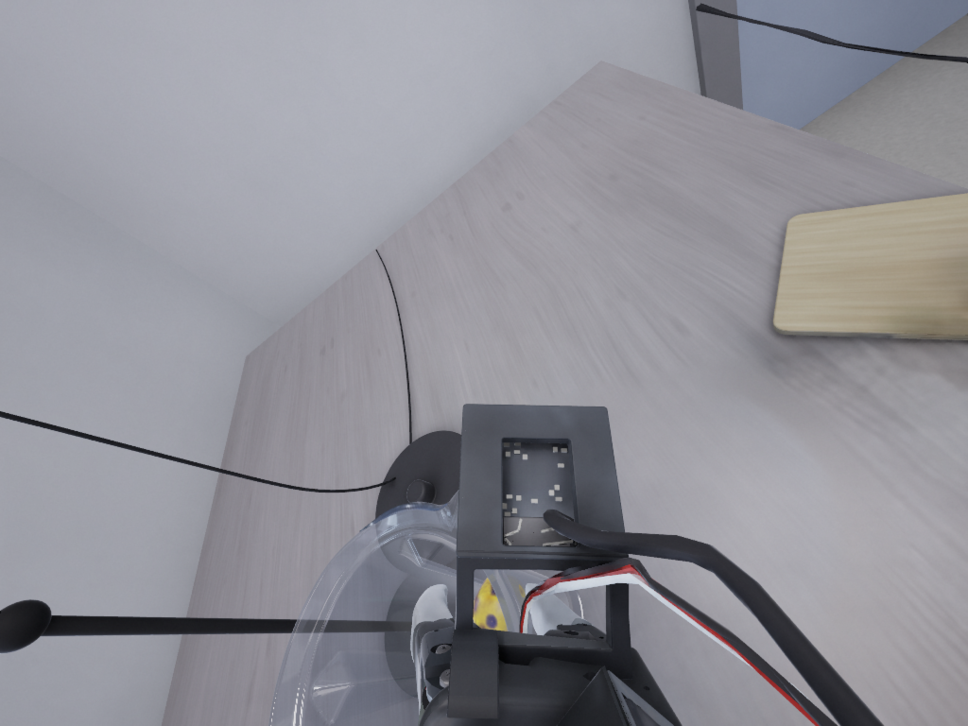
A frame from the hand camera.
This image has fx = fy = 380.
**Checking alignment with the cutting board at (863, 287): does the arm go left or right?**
right

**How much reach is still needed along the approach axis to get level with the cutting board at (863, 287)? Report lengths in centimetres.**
around 15 centimetres

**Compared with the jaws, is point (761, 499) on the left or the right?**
right

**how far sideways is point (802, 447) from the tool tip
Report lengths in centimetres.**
right: 26 centimetres

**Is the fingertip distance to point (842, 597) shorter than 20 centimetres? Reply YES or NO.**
NO

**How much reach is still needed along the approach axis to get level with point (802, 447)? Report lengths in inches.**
around 5 inches

